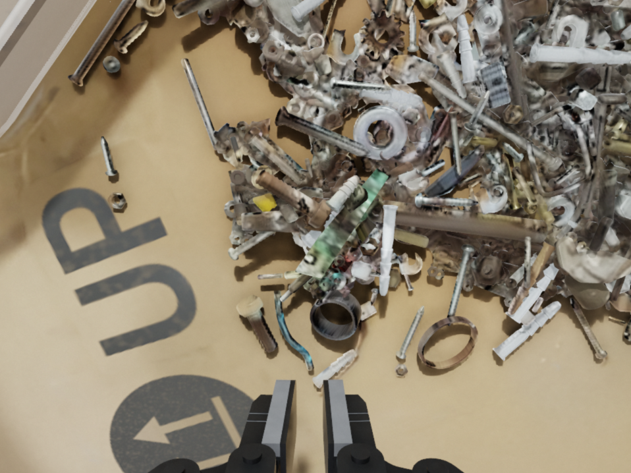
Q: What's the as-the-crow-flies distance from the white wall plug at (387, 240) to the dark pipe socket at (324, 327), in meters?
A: 0.054 m
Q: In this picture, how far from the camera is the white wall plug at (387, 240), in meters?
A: 0.200 m
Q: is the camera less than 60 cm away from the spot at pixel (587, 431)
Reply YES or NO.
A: YES
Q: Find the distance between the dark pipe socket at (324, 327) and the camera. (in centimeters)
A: 22.2 cm
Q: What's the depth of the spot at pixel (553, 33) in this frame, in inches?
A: 7.6 in
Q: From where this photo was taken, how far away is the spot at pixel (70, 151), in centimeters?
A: 20.9 cm
